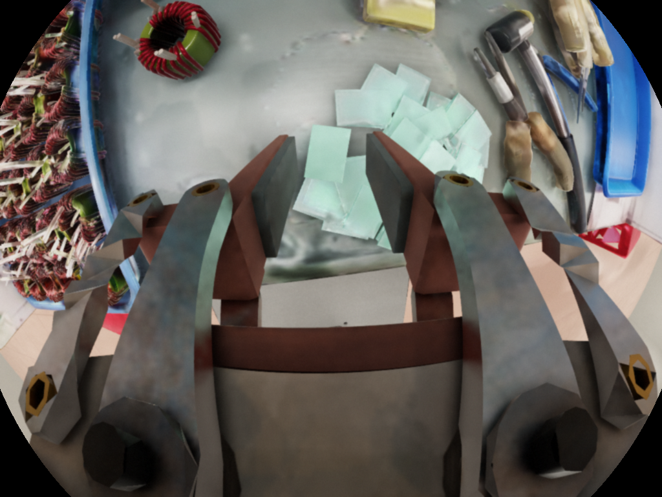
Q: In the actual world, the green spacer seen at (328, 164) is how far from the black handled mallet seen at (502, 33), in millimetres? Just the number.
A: 163
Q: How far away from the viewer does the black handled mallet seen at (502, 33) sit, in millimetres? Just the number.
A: 95
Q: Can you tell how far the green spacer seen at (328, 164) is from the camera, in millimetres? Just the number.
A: 144
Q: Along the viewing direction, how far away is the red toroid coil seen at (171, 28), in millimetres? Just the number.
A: 80
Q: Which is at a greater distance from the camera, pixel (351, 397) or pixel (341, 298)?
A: pixel (341, 298)
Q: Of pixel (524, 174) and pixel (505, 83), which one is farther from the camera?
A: pixel (524, 174)
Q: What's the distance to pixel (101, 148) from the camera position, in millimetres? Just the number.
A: 112
